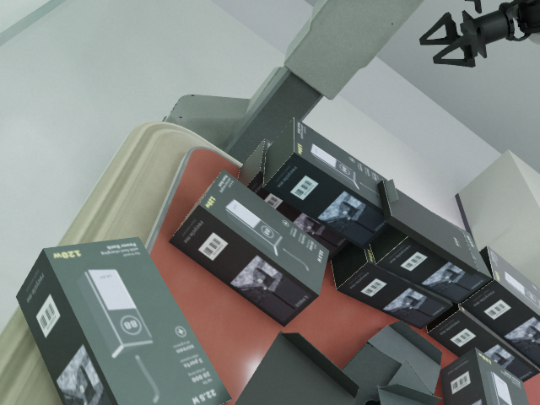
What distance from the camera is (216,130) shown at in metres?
1.781

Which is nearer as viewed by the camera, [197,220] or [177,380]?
[177,380]

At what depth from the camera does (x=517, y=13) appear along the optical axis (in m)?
1.125

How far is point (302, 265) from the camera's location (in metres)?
0.677

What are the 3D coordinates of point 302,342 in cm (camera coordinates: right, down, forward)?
(2.9, 12.5, 49.2)

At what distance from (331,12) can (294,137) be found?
73.8 cm

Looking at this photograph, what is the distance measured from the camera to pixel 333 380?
501 millimetres

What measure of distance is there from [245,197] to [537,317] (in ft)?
1.643

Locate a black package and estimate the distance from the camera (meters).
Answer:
(262, 236), 0.666 meters

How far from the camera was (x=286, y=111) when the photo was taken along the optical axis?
1.537 metres

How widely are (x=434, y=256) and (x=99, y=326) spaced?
0.509 meters

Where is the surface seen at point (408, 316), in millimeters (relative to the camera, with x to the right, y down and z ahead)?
(217, 179, 868)

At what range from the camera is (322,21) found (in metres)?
1.376

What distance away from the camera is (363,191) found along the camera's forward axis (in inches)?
29.83

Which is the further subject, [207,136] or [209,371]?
[207,136]

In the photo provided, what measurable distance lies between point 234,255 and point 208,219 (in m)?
0.053

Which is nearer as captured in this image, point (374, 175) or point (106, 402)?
point (106, 402)

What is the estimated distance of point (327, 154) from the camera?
0.769 meters
